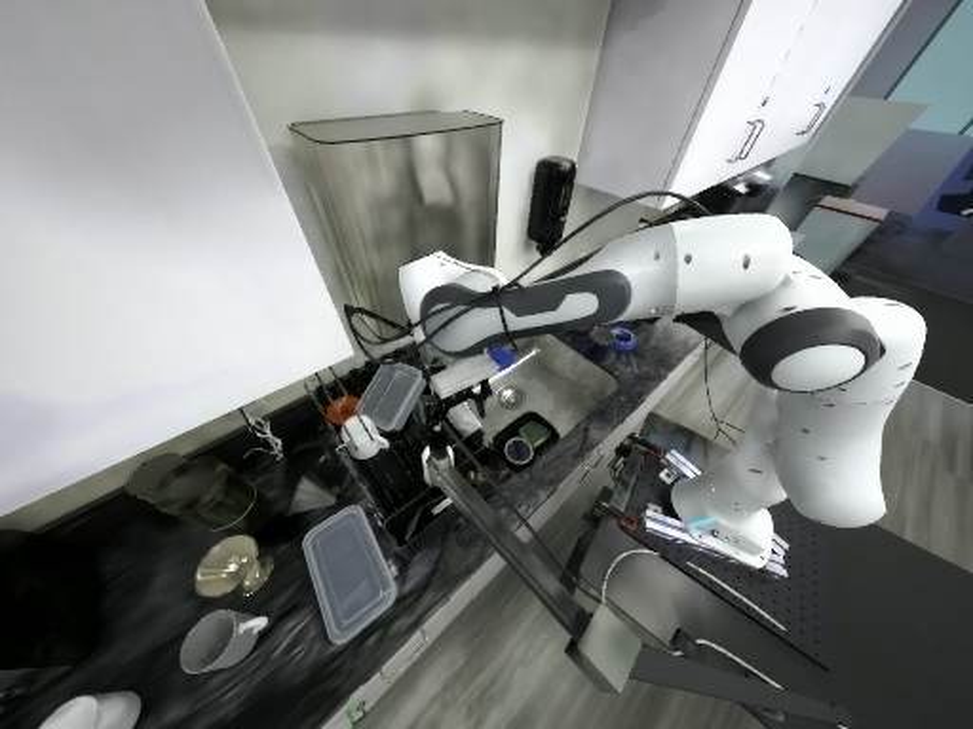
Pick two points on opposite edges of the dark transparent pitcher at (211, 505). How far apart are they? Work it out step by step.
True span ~ 12.9 cm
Edges: (203, 527), (227, 467)
Apparent span = sqrt((227 - 203)**2 + (527 - 467)**2) = 65 px
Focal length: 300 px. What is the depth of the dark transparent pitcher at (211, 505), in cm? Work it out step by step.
Distance from the camera = focal length * true span / apparent span = 300 * 12.9 / 65 = 59.5 cm
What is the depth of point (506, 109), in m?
0.736
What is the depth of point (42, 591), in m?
0.526
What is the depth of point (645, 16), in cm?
72.1
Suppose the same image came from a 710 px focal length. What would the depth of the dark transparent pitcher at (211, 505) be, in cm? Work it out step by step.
Distance from the camera = focal length * true span / apparent span = 710 * 12.9 / 65 = 140.9 cm
